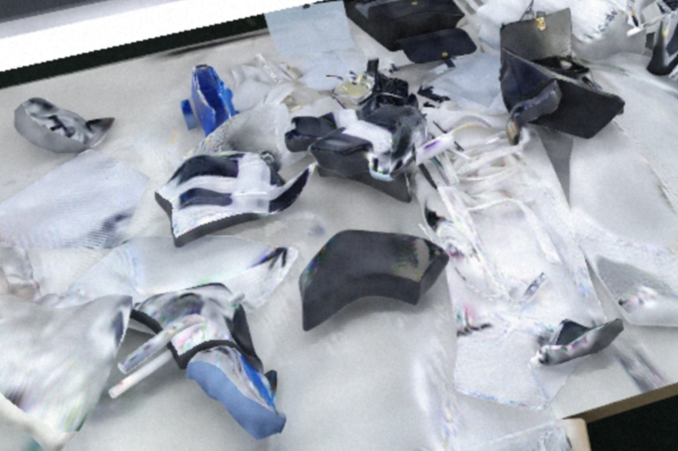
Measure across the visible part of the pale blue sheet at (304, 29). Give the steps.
Real span ≈ 20.4 cm
Edge pixels: (270, 35), (348, 22)
Span in pixels = √((348 - 270)² + (35 - 22)²) = 79 px
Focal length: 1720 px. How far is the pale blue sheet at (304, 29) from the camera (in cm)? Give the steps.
Depth = focal length × real span / span in pixels = 1720 × 20.4 / 79 = 444.2 cm
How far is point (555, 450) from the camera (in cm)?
334.2
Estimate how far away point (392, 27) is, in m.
4.34
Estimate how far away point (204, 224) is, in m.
3.76
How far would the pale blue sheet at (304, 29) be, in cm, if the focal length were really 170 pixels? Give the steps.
Depth = focal length × real span / span in pixels = 170 × 20.4 / 79 = 43.9 cm
